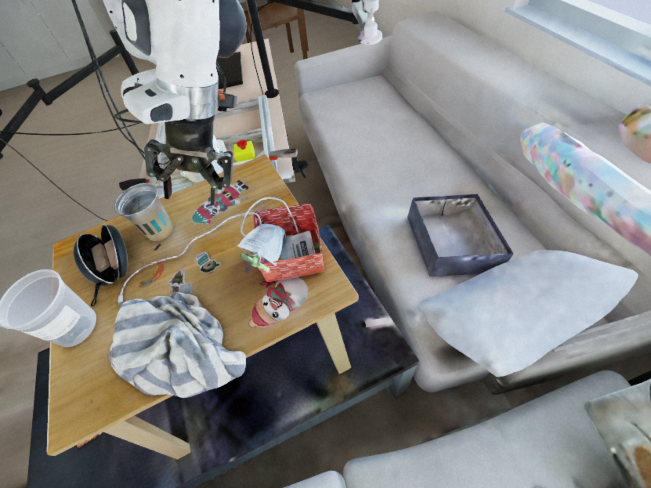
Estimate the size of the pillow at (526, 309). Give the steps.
Real size ≈ 52.1 cm
Edge pixels: (450, 345), (618, 266)
Apparent size = √((618 − 450)² + (345 − 266)²) = 186 px
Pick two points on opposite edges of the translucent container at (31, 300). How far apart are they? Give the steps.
Real size ≈ 12.1 cm
Edge pixels: (39, 338), (59, 275)
Apparent size = √((59 − 39)² + (338 − 275)²) = 66 px
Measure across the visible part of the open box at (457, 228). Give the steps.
Real size ≈ 32.9 cm
Edge pixels: (445, 195), (474, 273)
Apparent size = √((474 − 445)² + (273 − 195)²) = 83 px
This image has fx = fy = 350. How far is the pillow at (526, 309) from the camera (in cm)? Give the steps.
Distance from the camera = focal length × real size / apparent size = 350 × 52.1 / 186 = 98.0 cm
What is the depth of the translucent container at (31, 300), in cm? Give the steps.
Distance from the camera = focal length × real size / apparent size = 350 × 12.1 / 66 = 64.2 cm
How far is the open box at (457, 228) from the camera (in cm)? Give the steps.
Distance from the camera = focal length × real size / apparent size = 350 × 32.9 / 83 = 138.7 cm
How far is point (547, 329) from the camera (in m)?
0.945
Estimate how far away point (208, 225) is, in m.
0.857
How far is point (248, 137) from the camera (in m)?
1.379
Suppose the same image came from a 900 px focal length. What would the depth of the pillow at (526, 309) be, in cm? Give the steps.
Distance from the camera = focal length × real size / apparent size = 900 × 52.1 / 186 = 252.1 cm
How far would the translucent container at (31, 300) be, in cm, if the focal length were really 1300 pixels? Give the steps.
Distance from the camera = focal length × real size / apparent size = 1300 × 12.1 / 66 = 238.3 cm
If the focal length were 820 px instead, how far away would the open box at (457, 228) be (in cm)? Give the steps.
Distance from the camera = focal length × real size / apparent size = 820 × 32.9 / 83 = 325.0 cm
